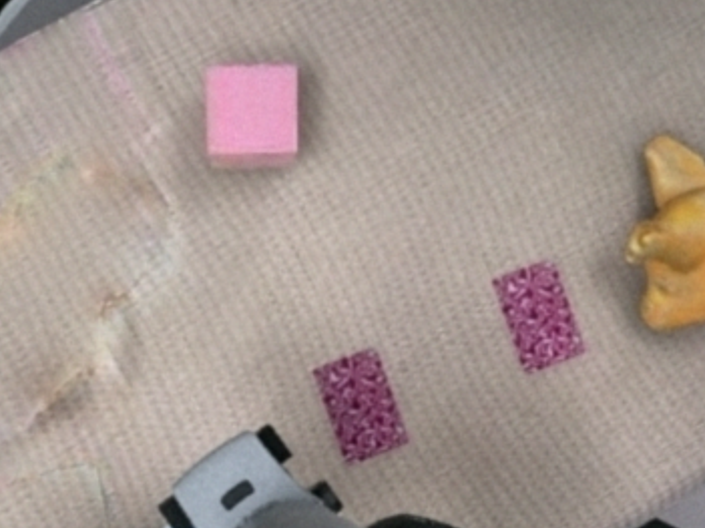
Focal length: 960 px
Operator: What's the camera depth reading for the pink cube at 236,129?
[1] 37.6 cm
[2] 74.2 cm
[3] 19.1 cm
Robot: 2
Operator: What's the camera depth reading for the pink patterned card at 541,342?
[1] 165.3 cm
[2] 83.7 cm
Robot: 2
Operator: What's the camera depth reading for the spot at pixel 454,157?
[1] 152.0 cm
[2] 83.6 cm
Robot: 2
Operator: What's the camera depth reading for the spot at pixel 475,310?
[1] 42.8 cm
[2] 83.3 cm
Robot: 2
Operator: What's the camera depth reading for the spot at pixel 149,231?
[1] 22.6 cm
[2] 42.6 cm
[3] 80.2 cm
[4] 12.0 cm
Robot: 3
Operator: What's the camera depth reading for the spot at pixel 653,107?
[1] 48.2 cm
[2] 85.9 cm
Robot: 2
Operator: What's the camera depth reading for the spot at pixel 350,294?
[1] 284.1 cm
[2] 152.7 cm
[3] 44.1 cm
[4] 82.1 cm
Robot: 4
